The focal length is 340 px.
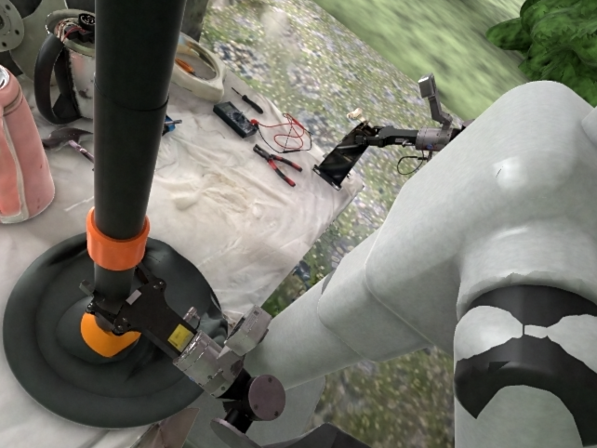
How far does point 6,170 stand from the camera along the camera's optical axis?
456 millimetres

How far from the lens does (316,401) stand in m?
1.13

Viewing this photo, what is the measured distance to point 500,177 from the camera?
312 millimetres

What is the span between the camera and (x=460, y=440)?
0.899 ft

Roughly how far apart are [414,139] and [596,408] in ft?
2.71

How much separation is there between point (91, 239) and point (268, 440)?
96.2 cm

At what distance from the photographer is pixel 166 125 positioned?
863 mm

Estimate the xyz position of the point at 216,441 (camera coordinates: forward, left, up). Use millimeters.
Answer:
(888, 250, -651)

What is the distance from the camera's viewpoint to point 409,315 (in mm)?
405

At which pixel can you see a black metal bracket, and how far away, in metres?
[345, 156], 1.049 metres

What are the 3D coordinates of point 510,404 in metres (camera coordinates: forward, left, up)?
(0.220, -0.129, -0.116)

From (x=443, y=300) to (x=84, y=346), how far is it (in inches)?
20.46

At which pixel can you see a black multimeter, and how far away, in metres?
(241, 129), 1.063 metres

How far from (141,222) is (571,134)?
376mm

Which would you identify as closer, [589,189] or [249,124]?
[589,189]

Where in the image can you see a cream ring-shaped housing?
(184,45)

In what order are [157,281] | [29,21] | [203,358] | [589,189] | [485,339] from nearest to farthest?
1. [485,339]
2. [589,189]
3. [203,358]
4. [157,281]
5. [29,21]

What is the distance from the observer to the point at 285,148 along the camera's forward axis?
1.15m

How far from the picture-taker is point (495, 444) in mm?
238

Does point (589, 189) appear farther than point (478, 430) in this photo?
Yes
